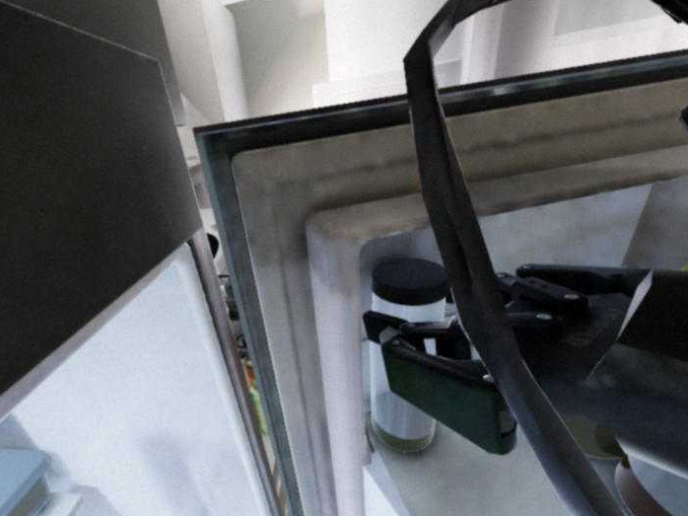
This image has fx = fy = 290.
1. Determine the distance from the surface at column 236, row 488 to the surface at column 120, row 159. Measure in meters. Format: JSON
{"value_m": 0.306}
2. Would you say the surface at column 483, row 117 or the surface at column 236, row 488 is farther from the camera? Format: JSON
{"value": "surface at column 236, row 488"}
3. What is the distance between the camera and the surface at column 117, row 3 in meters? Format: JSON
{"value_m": 0.124}
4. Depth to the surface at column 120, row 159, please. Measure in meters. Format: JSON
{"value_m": 0.109}
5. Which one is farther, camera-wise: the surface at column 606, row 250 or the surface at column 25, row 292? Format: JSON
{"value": "surface at column 606, row 250"}
